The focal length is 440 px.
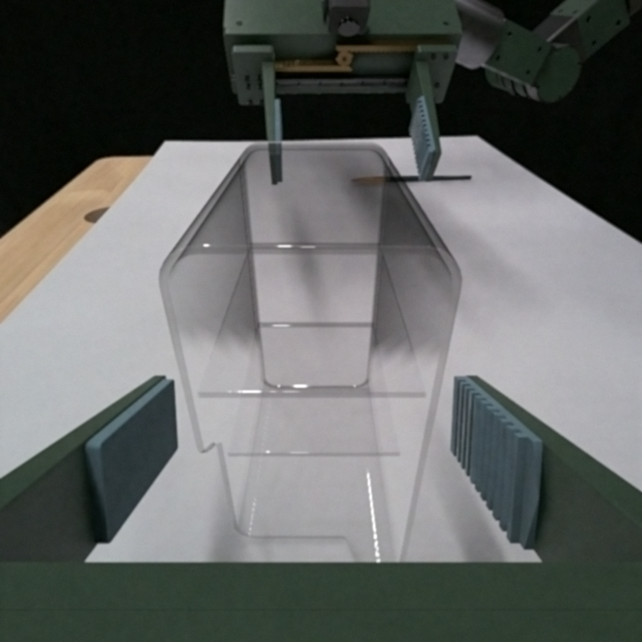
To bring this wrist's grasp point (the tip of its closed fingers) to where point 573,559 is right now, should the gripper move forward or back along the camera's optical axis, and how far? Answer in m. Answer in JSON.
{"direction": "back", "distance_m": 0.058}

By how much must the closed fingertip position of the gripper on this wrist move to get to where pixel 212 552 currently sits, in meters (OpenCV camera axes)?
(-0.039, 0.058, 0.030)

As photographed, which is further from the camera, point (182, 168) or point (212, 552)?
point (182, 168)

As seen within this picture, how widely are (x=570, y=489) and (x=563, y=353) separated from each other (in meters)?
0.21

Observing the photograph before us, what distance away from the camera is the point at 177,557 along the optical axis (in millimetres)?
163

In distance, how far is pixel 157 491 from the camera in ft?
0.61

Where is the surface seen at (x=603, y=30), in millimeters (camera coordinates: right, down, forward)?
(354, -363, 550)

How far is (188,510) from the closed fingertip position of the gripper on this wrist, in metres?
0.08

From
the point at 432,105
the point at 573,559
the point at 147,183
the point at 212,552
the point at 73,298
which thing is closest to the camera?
the point at 573,559

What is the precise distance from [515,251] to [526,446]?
322mm

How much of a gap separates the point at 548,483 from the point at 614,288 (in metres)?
0.30

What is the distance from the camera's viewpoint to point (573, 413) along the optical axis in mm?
223

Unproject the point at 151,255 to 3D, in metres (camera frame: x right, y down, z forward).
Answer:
(-0.141, -0.055, 0.367)

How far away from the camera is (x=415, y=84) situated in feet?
0.94

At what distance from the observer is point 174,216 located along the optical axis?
1.439ft

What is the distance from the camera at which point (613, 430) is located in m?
0.21

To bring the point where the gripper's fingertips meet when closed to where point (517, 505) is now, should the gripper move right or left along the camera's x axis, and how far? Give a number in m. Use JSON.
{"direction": "right", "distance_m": 0.043}

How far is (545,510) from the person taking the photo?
87mm

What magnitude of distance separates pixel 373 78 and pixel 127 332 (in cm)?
23.8

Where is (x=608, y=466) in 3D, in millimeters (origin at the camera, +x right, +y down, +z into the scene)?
(129, 65, 197)

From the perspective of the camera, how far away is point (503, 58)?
49.7cm

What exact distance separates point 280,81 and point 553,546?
310 millimetres

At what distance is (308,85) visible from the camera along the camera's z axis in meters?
0.31

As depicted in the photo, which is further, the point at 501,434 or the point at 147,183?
the point at 147,183

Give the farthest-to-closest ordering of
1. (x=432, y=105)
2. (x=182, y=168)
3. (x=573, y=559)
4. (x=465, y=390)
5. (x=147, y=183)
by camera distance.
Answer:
(x=182, y=168) > (x=147, y=183) > (x=432, y=105) > (x=465, y=390) > (x=573, y=559)

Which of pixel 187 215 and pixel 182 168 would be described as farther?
pixel 182 168
